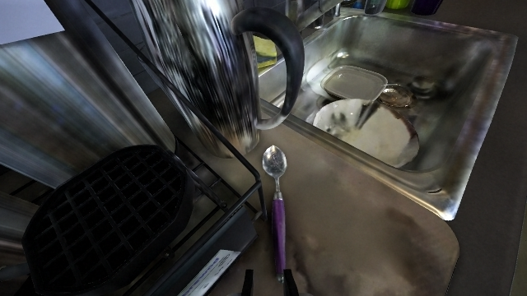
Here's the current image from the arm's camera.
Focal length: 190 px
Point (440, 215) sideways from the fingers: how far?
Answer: Right 20.3 centimeters
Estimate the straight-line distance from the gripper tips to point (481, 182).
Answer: 29.6 centimeters
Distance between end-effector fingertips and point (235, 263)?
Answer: 5.5 centimeters
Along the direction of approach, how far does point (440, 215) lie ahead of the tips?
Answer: 5.6 centimeters
